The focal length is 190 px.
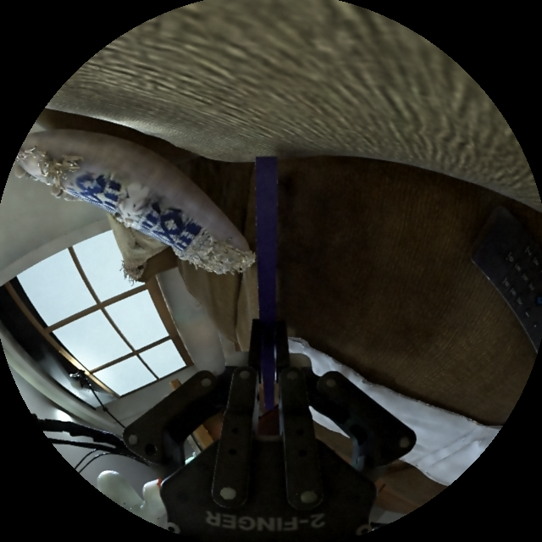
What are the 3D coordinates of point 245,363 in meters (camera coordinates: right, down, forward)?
(-0.014, 0.049, 0.093)

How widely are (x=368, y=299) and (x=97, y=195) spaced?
33.1 centimetres

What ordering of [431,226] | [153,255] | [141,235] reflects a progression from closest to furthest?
1. [431,226]
2. [141,235]
3. [153,255]

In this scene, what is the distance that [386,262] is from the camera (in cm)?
15.2

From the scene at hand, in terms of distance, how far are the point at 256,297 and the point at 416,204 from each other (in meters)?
0.296

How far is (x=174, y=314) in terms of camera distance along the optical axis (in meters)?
1.577

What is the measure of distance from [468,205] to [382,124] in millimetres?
124

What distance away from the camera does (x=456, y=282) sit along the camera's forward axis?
101 mm

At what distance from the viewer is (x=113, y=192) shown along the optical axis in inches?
6.20

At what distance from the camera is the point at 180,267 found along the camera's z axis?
2.617 ft

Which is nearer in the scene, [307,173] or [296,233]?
[307,173]

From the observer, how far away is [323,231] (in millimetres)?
200

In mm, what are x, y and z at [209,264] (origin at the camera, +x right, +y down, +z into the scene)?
(-94, -10, 283)

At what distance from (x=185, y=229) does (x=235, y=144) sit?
0.172 meters

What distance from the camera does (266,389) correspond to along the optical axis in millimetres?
154

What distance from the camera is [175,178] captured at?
20.3 cm

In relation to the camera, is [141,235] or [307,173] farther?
[141,235]

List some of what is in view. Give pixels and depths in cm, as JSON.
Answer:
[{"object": "purple book", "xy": [268, 210], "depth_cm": 9.1}]
